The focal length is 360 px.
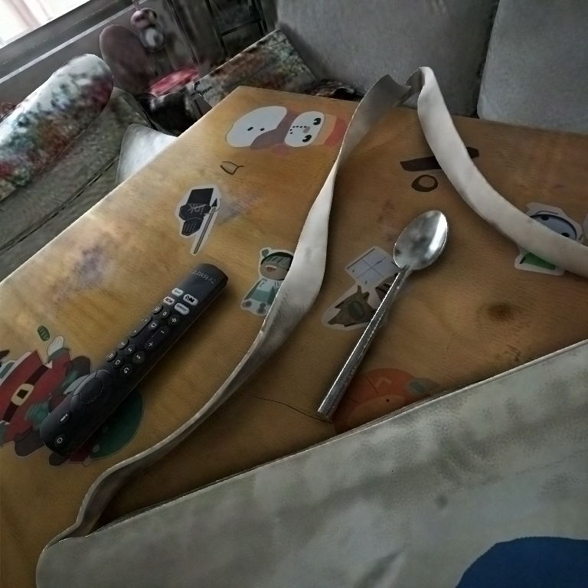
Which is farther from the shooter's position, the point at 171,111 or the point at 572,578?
the point at 171,111

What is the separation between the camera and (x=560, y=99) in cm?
91.0

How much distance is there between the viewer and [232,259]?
29.2cm

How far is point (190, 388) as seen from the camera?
0.23m

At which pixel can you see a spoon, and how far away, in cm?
(429, 241), 25.1 cm

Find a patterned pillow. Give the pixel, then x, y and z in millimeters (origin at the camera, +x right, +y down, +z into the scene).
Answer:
(63, 112), at (-815, -642, 1261)

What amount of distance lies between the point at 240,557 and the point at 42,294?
28.4cm

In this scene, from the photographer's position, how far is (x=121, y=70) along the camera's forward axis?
1552 mm

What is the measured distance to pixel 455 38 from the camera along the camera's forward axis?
1.01 m

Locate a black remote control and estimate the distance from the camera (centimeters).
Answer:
(86, 398), 22.7 centimeters

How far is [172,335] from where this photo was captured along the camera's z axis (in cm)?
24.4

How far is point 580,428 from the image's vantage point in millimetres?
161

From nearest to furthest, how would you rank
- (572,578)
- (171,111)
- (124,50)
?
(572,578) < (171,111) < (124,50)

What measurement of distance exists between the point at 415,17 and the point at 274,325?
4.061ft

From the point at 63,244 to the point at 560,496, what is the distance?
0.43 meters

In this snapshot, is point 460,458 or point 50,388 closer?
point 460,458

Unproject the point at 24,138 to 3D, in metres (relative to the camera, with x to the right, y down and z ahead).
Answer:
(-0.928, -0.537, 1.227)

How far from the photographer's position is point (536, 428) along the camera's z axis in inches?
6.57

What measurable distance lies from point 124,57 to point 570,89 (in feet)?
5.38

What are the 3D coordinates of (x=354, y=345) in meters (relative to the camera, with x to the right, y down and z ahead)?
(0.038, 0.032, 0.223)

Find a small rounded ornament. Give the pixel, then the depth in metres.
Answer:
(155, 37), 1.551 metres
